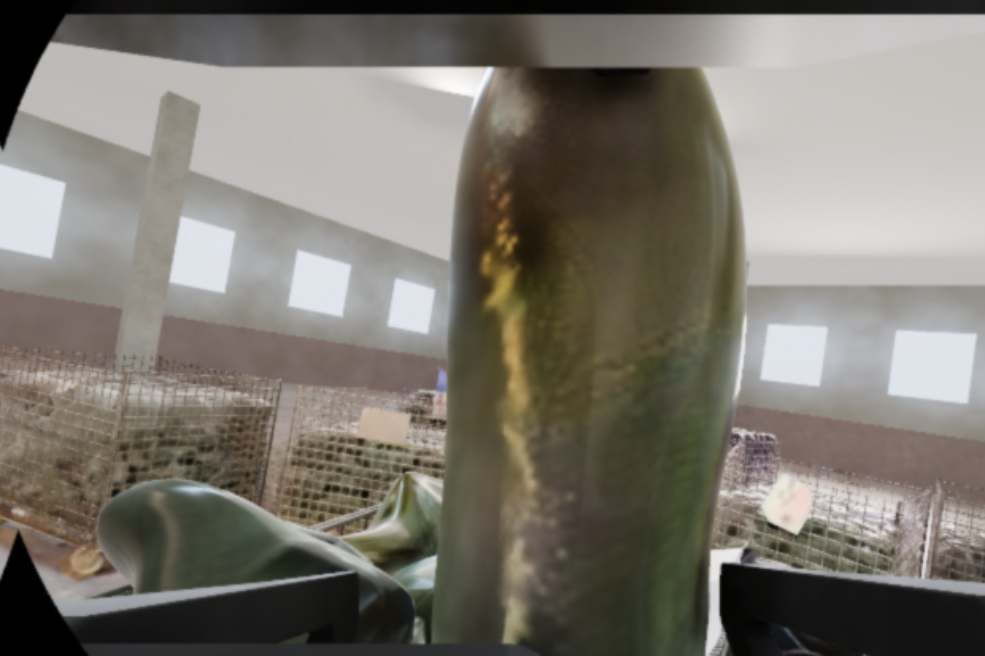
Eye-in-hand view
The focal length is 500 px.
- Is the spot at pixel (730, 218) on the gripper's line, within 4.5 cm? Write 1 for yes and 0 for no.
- 0
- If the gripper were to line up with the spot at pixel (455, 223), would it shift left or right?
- left
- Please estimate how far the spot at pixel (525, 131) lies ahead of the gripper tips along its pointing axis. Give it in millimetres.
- 9 mm
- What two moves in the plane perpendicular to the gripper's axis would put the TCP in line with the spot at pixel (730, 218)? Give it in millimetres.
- right by 49 mm, then up by 94 mm
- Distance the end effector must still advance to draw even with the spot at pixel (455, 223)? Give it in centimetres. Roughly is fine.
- 3 cm
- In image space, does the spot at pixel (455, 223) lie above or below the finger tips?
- above
